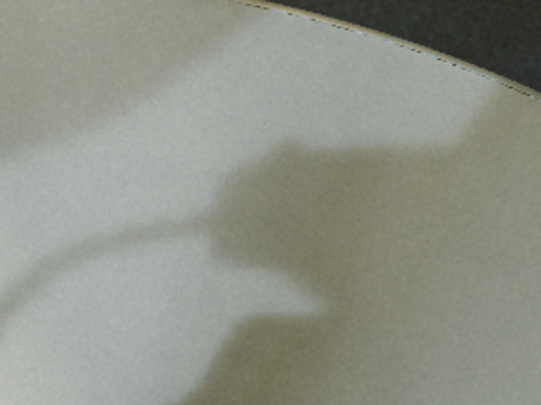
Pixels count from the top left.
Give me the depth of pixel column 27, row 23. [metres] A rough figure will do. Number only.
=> 0.30
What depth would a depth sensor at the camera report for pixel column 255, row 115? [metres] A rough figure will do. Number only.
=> 0.30
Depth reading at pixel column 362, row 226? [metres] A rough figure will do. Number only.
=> 0.30
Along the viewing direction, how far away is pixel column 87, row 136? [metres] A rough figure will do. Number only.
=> 0.30
